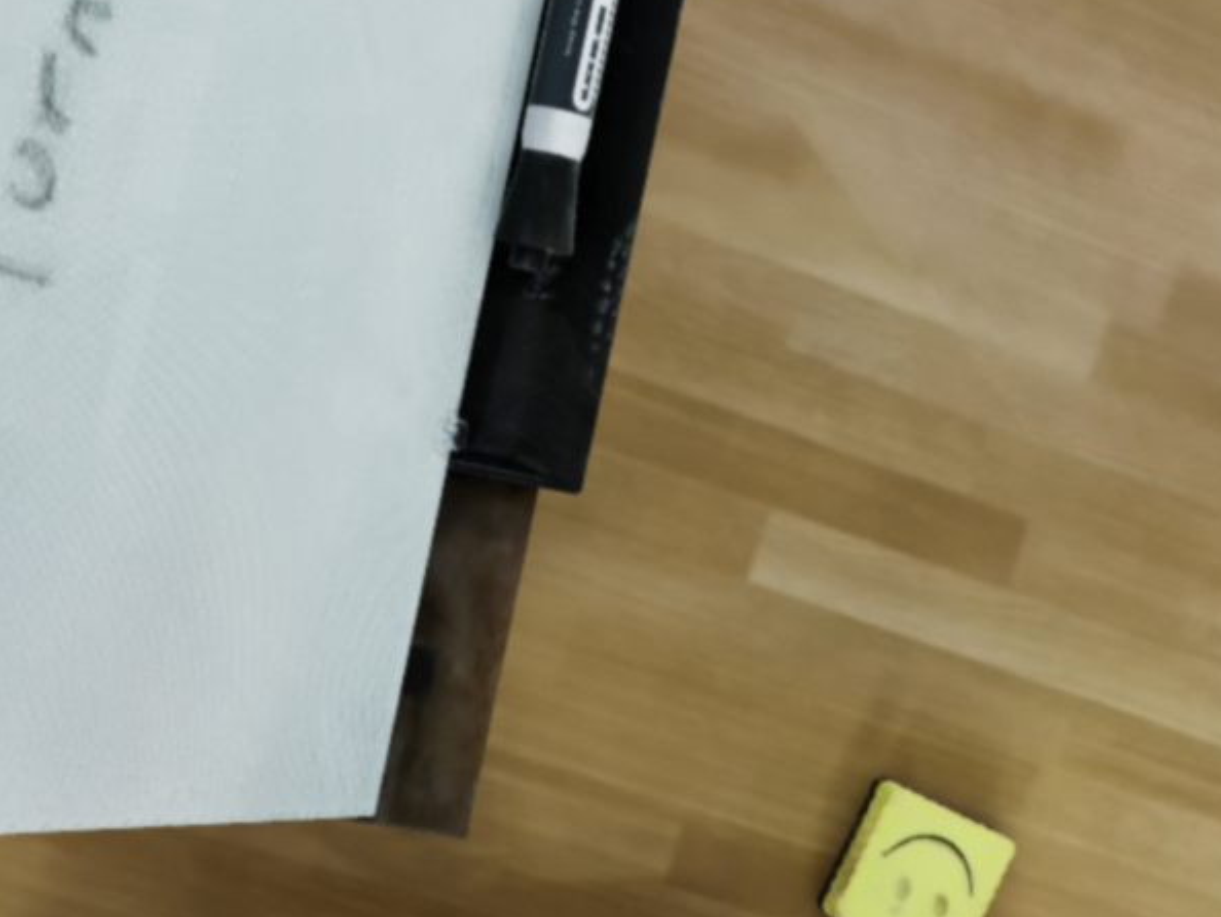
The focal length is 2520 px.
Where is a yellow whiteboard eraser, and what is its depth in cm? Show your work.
Position in the image: (934, 850)
Opposite edges: (845, 841), (987, 908)
Size in the image = sqrt((987 - 845)^2 + (908 - 841)^2) = 157 px
Real size: about 5.5 cm
Depth = focal length * real size / size in the image = 2520 * 5.5 / 157 = 88.3 cm
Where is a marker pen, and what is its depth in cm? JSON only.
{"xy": [562, 75], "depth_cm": 63.0}
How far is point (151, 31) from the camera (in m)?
0.515
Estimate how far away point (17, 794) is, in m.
0.518
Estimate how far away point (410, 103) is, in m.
0.596
